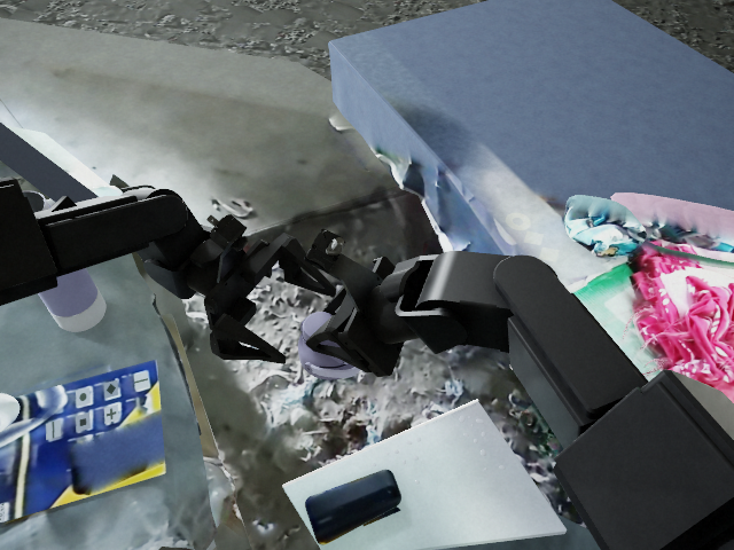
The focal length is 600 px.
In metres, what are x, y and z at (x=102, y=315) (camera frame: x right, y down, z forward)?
(-0.379, 0.058, 0.859)

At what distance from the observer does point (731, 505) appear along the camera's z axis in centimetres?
31.2

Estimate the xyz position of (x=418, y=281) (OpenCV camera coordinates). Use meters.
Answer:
(0.046, 0.006, 0.535)

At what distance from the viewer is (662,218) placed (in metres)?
0.716

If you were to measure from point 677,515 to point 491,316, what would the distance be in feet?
0.632

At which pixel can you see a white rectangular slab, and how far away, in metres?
(432, 461), 0.876 metres

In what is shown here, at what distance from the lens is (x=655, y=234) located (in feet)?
2.300

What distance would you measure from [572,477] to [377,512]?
49.5 centimetres

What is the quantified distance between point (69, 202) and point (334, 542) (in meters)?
0.541

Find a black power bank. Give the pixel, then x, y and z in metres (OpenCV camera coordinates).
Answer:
(345, 509), at (-0.029, 0.319, 0.817)

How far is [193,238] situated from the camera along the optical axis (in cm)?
67.8

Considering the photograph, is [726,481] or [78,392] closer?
[726,481]

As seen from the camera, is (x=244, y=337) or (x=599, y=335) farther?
(x=244, y=337)

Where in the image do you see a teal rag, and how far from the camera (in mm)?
(609, 221), 699 mm

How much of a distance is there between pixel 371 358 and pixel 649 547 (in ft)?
0.894

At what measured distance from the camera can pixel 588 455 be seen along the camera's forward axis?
0.368 m

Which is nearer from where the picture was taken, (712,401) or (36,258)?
(712,401)

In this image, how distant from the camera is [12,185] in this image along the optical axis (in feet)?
1.727

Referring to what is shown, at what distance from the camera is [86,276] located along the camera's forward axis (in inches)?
31.97

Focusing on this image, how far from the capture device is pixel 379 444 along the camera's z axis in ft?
2.930
